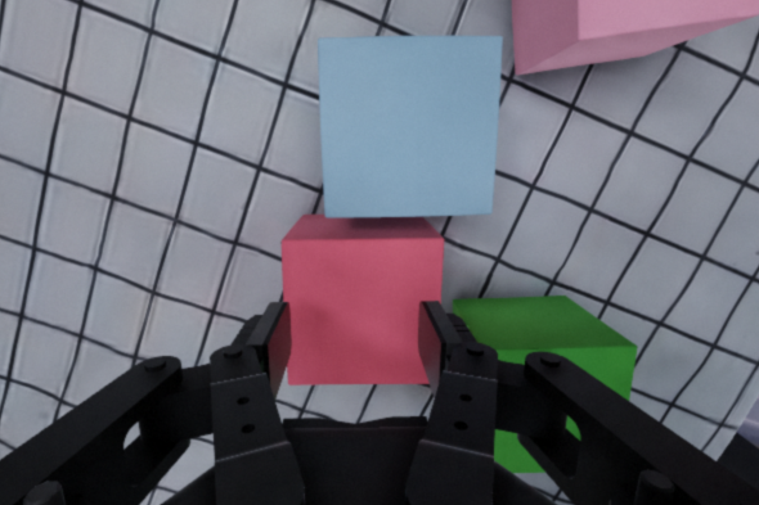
The Euclidean distance from the gripper fingertips to the light blue cube located at (387, 95) is 9.2 centimetres.
The Euclidean distance from the gripper fingertips to point (412, 249) is 4.4 centimetres.
The Euclidean distance from the gripper fingertips to point (317, 351) is 4.1 centimetres.
The Euclidean distance from the gripper fingertips to point (395, 26) is 16.5 centimetres.
